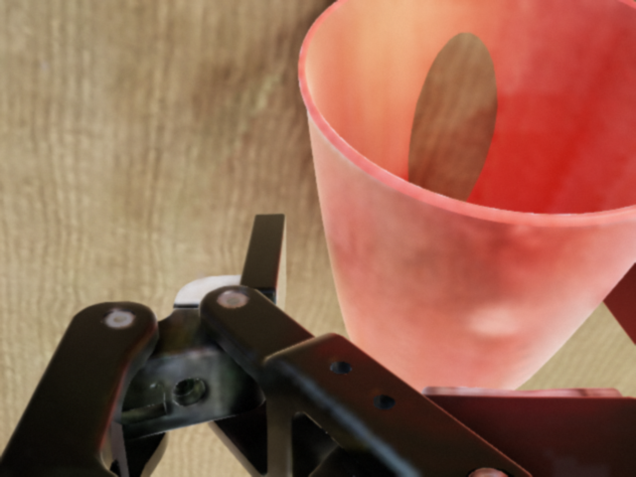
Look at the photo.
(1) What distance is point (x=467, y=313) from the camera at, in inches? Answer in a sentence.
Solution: The distance from the camera to point (x=467, y=313) is 5.0 inches.
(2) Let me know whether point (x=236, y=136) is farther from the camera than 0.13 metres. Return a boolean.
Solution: true
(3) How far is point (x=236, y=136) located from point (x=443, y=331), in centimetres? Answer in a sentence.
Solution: From point (x=236, y=136) to point (x=443, y=331) it is 7.9 centimetres.
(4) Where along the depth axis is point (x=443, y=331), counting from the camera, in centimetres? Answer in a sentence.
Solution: The estimated depth of point (x=443, y=331) from the camera is 13.4 centimetres.
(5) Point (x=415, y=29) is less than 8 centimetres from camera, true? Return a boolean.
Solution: false
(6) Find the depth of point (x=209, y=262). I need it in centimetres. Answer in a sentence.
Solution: In this image, the depth of point (x=209, y=262) is roughly 20.5 centimetres.
